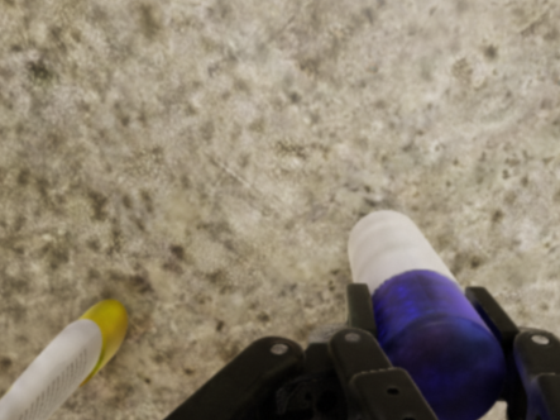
gripper line-up move for the white tube located at (x=73, y=347) (mm) ... left 148, down 40
the white tube located at (x=73, y=347) observed depth (mm) ... 221
